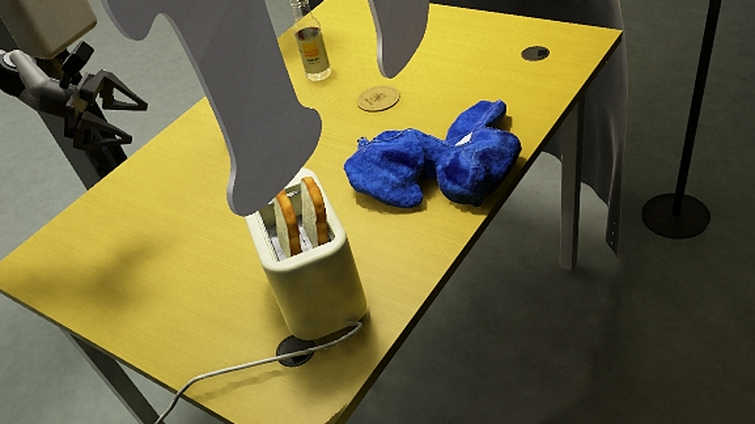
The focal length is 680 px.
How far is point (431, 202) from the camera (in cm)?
122.9
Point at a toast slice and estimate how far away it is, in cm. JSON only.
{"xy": [312, 196], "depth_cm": 96.0}
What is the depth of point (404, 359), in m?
1.911
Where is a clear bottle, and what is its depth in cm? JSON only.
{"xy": [306, 38], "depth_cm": 149.1}
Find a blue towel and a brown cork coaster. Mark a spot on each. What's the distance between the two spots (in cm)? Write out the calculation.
Blue towel: at (398, 166), depth ≈ 121.4 cm
Brown cork coaster: at (386, 94), depth ≈ 148.0 cm
Gap in the image plane ≈ 19.5 cm
Depth gap = 148.0 - 121.4 = 26.6 cm
Total distance = √(gap in the image plane² + depth gap²) = √(19.5² + 26.6²) = 33.0 cm
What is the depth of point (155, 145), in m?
1.494
